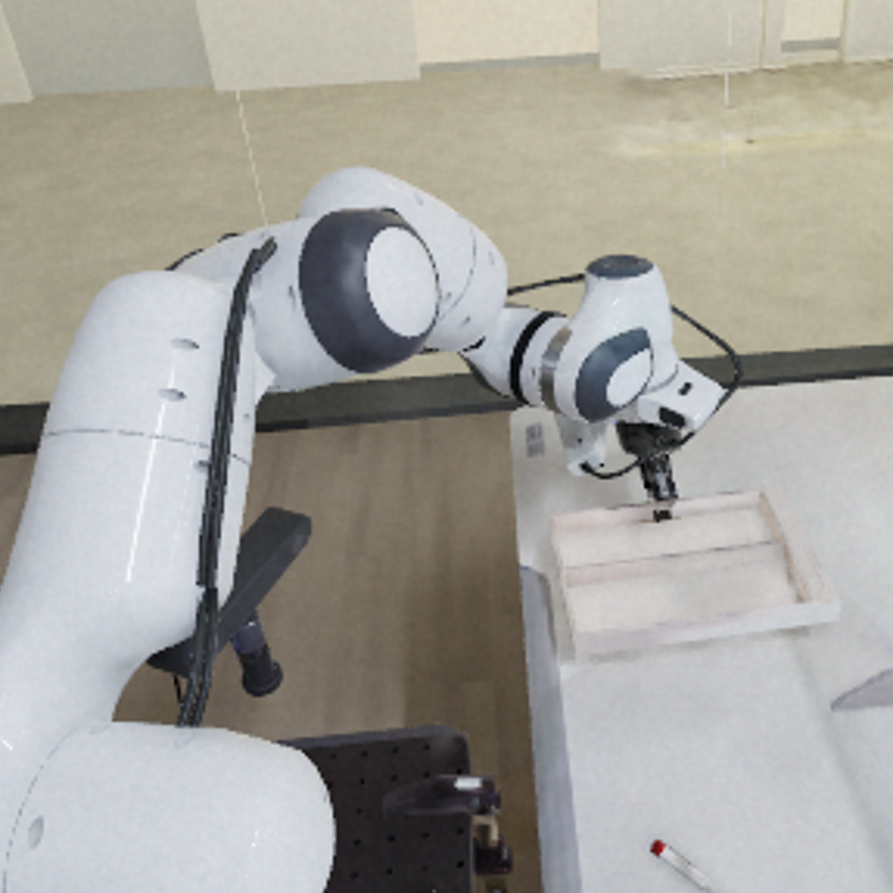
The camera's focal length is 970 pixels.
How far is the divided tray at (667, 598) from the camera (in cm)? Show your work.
Actual span ≈ 29.4 cm
Opposite edges: (560, 585), (818, 550)
Apparent span = √((818 − 560)² + (585 − 550)²) = 260 px
Depth = focal length × actual span / apparent span = 970 × 29.4 / 260 = 109.7 cm
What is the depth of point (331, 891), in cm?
81.0
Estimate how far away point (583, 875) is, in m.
0.86
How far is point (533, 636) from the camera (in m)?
1.10
